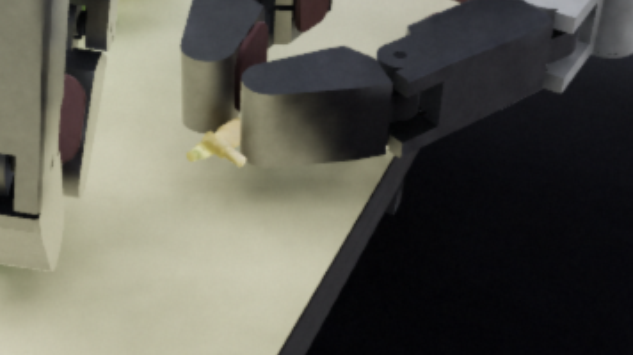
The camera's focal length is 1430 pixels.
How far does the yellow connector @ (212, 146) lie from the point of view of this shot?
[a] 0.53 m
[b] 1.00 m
[a]
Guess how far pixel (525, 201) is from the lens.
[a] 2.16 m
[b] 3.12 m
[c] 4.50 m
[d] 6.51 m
[a]
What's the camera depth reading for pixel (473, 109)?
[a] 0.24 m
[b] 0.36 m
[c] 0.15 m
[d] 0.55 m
[d]
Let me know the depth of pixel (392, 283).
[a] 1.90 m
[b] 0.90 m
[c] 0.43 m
[a]
